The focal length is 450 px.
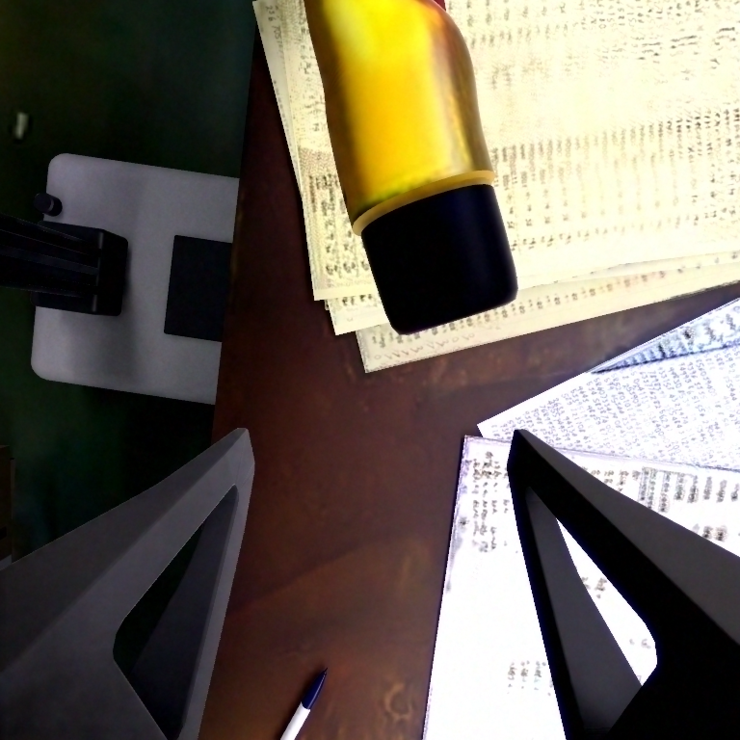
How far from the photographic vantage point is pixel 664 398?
273 mm

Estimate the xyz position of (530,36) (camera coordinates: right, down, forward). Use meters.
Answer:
(0.091, -0.190, 0.254)

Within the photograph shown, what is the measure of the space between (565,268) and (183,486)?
0.813 feet

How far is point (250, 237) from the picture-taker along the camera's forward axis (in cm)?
27.2

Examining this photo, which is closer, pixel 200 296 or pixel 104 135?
pixel 200 296

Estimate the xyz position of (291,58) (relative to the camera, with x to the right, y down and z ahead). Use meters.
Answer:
(-0.045, -0.179, 0.257)

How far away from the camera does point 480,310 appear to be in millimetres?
131

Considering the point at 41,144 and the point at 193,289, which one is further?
the point at 41,144

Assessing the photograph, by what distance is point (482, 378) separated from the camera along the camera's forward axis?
10.86 inches

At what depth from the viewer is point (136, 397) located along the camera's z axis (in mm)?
1124

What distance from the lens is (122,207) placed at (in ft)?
2.94

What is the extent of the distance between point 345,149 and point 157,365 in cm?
89.9

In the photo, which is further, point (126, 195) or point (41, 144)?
point (41, 144)

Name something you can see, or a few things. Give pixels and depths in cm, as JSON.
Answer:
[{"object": "white pen", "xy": [314, 692], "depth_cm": 28.5}, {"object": "cream form sheet", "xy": [266, 19], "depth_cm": 25.8}]

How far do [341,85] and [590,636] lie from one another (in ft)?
0.50

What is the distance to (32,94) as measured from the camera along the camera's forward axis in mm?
1074

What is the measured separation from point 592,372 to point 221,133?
1.10 m

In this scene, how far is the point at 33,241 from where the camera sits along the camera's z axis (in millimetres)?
678
